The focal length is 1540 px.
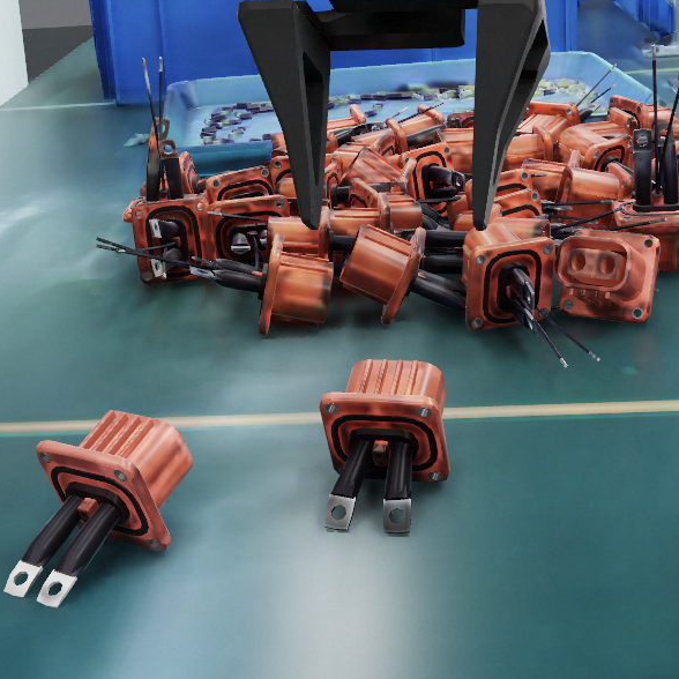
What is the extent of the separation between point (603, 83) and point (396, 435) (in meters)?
0.68

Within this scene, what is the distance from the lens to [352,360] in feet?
2.08

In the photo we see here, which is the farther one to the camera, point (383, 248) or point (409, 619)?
point (383, 248)

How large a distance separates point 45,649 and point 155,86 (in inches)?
32.54

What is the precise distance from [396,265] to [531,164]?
160mm

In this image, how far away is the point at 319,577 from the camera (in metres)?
0.46

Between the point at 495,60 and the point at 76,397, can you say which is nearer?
the point at 495,60

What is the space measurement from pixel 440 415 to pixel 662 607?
0.323 ft

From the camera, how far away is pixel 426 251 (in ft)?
2.31

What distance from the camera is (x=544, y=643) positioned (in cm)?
41.9

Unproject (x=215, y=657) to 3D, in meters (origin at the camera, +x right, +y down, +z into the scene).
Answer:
(-0.034, 0.086, 0.422)

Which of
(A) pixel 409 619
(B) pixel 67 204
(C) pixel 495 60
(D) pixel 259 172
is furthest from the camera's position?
(B) pixel 67 204

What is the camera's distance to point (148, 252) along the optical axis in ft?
2.44

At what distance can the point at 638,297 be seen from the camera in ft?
2.15

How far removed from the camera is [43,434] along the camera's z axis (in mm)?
579

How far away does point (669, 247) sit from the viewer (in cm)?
71.5

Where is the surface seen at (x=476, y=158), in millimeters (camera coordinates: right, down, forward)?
(46, -61, 521)

